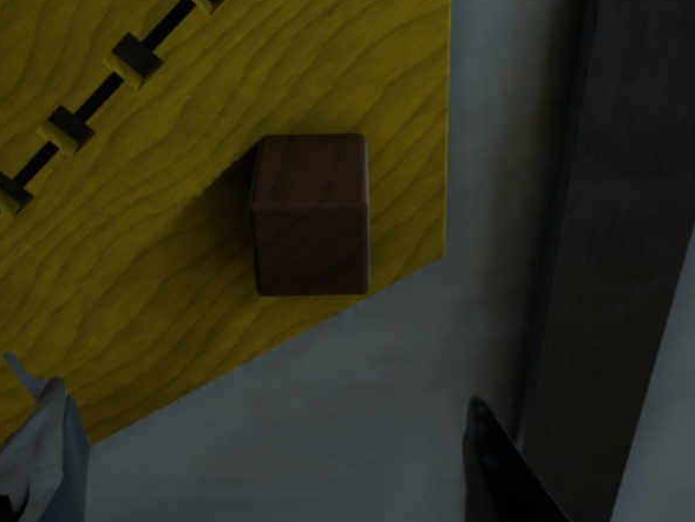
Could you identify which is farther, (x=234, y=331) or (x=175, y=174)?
(x=234, y=331)

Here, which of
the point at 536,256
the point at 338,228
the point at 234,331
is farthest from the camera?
the point at 536,256

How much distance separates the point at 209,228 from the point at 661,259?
0.103 m

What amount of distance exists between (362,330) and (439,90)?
0.086m

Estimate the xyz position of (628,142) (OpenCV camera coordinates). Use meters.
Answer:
(0.058, -0.025, 0.176)

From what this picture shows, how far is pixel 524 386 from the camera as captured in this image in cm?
23.6

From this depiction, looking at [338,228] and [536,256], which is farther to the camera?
[536,256]

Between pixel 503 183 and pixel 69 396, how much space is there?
119mm

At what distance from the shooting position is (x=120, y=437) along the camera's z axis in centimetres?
25.0

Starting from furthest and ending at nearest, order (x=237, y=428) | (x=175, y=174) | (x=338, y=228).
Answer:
(x=237, y=428) > (x=175, y=174) > (x=338, y=228)

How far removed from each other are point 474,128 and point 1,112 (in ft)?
0.317

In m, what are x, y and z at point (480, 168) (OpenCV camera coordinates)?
(0.030, -0.021, 0.193)

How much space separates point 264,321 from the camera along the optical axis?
0.186 metres

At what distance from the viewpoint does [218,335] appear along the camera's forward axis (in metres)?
0.188

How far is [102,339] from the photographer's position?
0.189 metres

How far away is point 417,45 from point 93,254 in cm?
7.9

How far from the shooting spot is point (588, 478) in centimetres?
24.4

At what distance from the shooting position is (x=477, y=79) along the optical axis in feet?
0.588

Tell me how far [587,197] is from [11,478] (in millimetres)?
134

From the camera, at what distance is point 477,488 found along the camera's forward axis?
0.097 metres

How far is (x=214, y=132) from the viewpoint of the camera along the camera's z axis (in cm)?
15.9

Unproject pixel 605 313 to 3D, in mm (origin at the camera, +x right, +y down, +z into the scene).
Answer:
(62, 13, 205)
